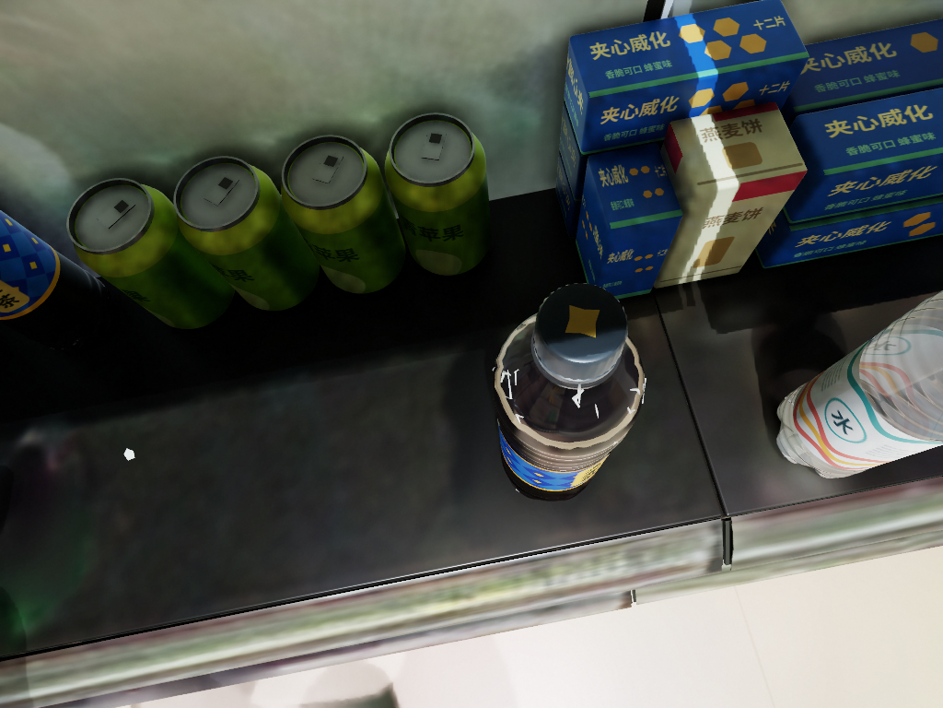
**Let me know the length of the green can at column 449, row 154. Report lengths in inches. Leave out the unit.**
4.6

**Figure out whether the water bottle at column 888, row 413 or the green can at column 449, row 154 is nearer the camera.**
water bottle

**Check whether the width of the green can at column 449, row 154 is under 6 in. Return a boolean.**
true

**The green can at column 449, row 154 to the water bottle at column 888, row 413, how far in inches? Leave out the unit.**
10.9

**Tell me the distance from the viewpoint to the blue label bottle at column 47, row 312. Report lengths in inches. Leave out the unit.**
16.4

